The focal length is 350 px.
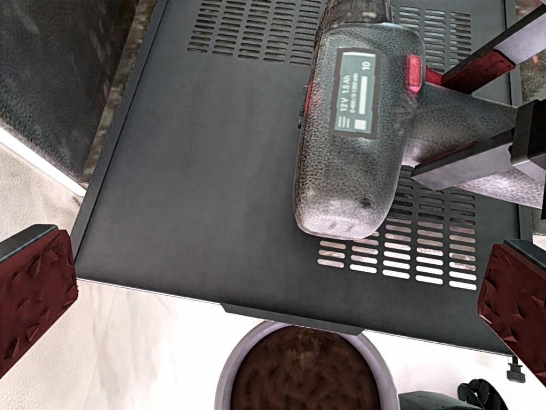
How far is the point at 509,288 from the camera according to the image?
0.07 metres

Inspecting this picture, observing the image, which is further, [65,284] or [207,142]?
[207,142]

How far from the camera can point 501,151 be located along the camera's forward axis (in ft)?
0.48

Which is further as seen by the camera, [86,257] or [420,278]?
[420,278]

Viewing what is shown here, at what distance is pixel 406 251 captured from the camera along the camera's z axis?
0.26m

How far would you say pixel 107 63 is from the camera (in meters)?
0.31

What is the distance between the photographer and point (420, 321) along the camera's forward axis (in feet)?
0.81

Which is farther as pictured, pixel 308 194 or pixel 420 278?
pixel 420 278

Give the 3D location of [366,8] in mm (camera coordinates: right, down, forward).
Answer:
(54, -113, 202)

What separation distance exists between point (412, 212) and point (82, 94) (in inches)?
10.75

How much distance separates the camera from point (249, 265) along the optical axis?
26.1cm

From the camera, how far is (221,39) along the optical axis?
1.089 ft

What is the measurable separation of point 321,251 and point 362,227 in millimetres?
243

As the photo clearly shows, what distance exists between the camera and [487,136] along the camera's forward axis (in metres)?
0.18

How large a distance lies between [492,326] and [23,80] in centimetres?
26.4

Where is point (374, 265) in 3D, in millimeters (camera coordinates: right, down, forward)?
(75, 44, 261)

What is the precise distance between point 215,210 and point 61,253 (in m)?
0.20
